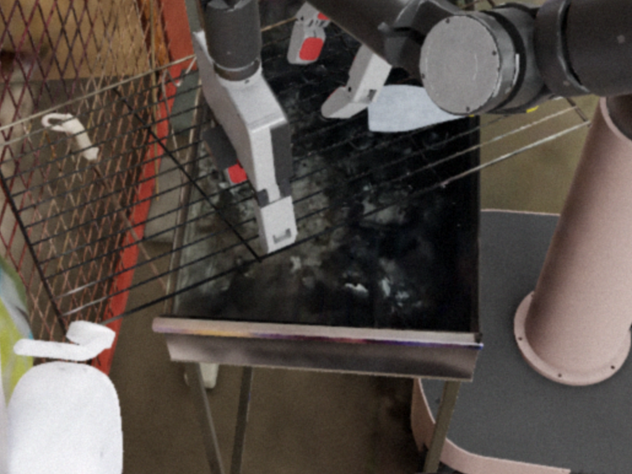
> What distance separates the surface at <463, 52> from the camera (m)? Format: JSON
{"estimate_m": 0.75}
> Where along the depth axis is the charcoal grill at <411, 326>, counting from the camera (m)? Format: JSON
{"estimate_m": 1.21}
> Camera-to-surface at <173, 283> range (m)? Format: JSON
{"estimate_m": 1.21}
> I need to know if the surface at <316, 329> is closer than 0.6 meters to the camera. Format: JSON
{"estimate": false}
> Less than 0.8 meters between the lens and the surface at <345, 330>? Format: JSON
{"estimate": false}
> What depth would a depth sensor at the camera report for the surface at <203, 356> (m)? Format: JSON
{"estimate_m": 1.20}
